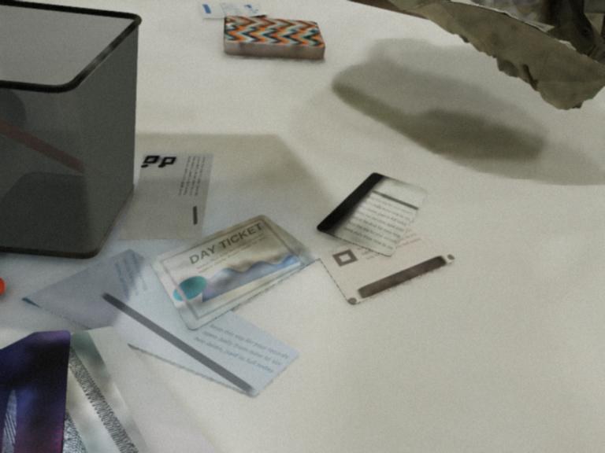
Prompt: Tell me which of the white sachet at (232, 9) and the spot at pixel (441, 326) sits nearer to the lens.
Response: the spot at pixel (441, 326)

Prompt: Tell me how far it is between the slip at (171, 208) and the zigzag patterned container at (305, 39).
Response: 29.7 centimeters

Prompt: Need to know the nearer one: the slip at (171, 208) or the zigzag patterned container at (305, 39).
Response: the slip

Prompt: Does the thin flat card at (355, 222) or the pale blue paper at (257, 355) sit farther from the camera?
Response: the thin flat card

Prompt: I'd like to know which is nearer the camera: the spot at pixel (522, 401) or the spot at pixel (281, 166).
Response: the spot at pixel (522, 401)

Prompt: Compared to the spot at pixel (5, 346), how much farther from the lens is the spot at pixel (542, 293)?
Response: 6.3 centimeters

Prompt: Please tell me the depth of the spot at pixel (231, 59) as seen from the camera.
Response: 51.8 centimeters

